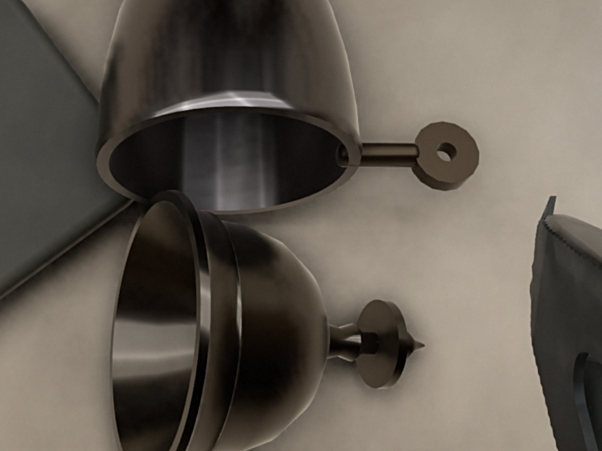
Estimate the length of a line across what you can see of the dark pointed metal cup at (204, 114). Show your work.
Real span ≈ 5.3 cm
Endpoints: (112, 188), (333, 12)
Span in pixels = √((333 - 112)² + (188 - 12)²) = 283 px
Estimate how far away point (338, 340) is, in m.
0.18
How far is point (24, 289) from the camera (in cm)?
19.3
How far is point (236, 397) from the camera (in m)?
0.15
